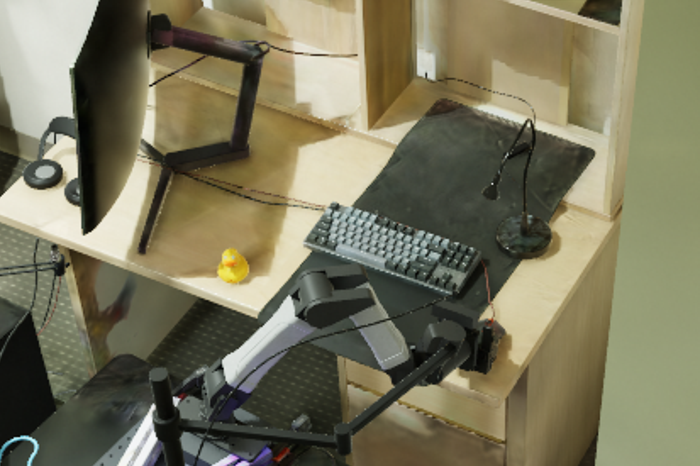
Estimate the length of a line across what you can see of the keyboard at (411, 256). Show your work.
Physical size ≈ 35.8 cm
Edge pixels: (315, 224), (471, 276)
Apparent size = sqrt((471 - 315)^2 + (276 - 224)^2) = 164 px
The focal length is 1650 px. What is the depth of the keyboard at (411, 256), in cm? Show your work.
Distance from the camera = focal length * physical size / apparent size = 1650 * 35.8 / 164 = 360.2 cm
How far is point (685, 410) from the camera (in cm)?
241.5
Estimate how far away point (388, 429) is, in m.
3.74
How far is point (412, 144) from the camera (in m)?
3.68
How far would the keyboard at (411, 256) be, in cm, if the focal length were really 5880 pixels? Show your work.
Distance from the camera = focal length * physical size / apparent size = 5880 * 35.8 / 164 = 1283.6 cm
